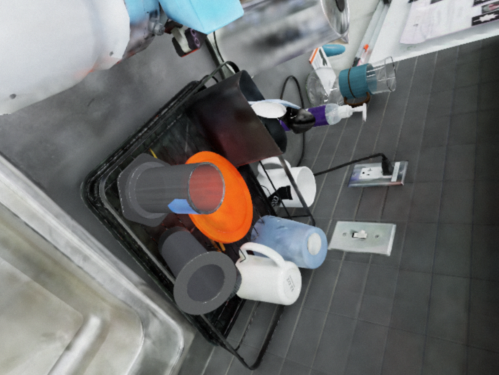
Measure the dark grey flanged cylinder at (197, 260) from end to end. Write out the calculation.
Actual size ≈ 12.0 cm
Opposite edges: (187, 229), (213, 310)
Size in the image = sqrt((213 - 187)^2 + (310 - 229)^2) = 85 px
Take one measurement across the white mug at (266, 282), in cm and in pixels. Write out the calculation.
Actual size ≈ 9.2 cm
Opposite edges: (264, 301), (272, 248)
Size in the image = sqrt((272 - 264)^2 + (301 - 248)^2) = 54 px
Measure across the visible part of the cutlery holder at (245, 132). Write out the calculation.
Actual size ≈ 15.0 cm
Opposite edges: (212, 85), (259, 160)
Size in the image = sqrt((259 - 212)^2 + (160 - 85)^2) = 89 px
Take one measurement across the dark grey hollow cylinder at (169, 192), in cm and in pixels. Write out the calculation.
Actual size ≈ 14.4 cm
Opposite edges: (117, 185), (223, 200)
Size in the image = sqrt((223 - 117)^2 + (200 - 185)^2) = 107 px
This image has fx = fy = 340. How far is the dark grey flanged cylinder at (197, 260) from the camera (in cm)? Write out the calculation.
Distance from the camera = focal length * actual size / size in the image = 340 * 12.0 / 85 = 48.0 cm
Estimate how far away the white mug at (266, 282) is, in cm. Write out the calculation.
Distance from the camera = focal length * actual size / size in the image = 340 * 9.2 / 54 = 57.9 cm
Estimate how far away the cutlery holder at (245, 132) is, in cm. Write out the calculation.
Distance from the camera = focal length * actual size / size in the image = 340 * 15.0 / 89 = 57.3 cm
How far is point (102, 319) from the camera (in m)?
0.60
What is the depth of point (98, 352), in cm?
56.9
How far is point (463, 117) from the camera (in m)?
0.72
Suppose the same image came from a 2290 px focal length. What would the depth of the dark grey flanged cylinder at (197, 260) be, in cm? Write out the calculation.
Distance from the camera = focal length * actual size / size in the image = 2290 * 12.0 / 85 = 323.3 cm
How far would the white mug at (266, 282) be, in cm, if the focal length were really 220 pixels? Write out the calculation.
Distance from the camera = focal length * actual size / size in the image = 220 * 9.2 / 54 = 37.5 cm
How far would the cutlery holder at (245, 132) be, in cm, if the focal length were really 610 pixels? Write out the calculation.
Distance from the camera = focal length * actual size / size in the image = 610 * 15.0 / 89 = 102.8 cm
